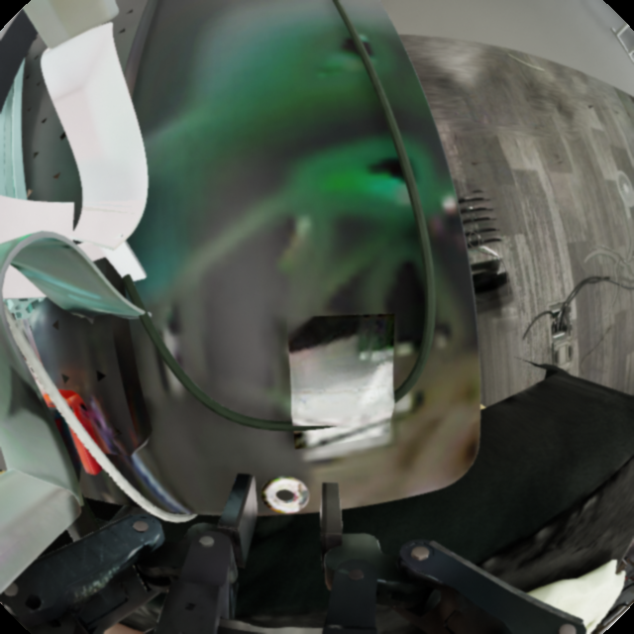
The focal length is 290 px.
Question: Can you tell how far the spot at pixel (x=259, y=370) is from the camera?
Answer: About 11.3cm.

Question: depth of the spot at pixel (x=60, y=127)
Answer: The depth is 9.3cm.

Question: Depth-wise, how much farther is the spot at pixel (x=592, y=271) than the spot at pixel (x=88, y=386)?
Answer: Roughly 83.4cm farther from the camera.

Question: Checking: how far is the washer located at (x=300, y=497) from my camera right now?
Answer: Looks like 11.3cm.

